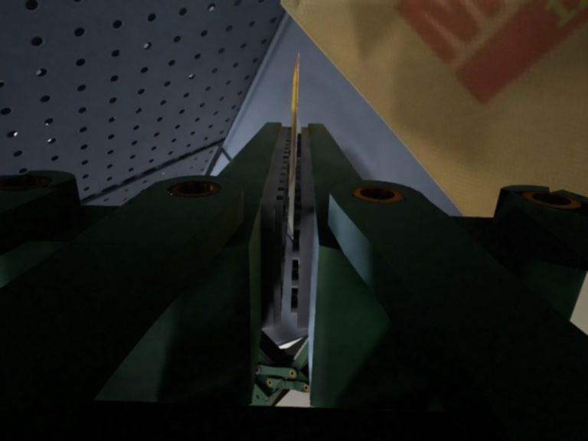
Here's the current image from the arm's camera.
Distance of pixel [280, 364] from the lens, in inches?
~17.6 inches

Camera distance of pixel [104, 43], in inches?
~10.4 inches

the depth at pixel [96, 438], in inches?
~0.9 inches

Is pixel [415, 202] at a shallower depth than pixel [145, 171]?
Yes

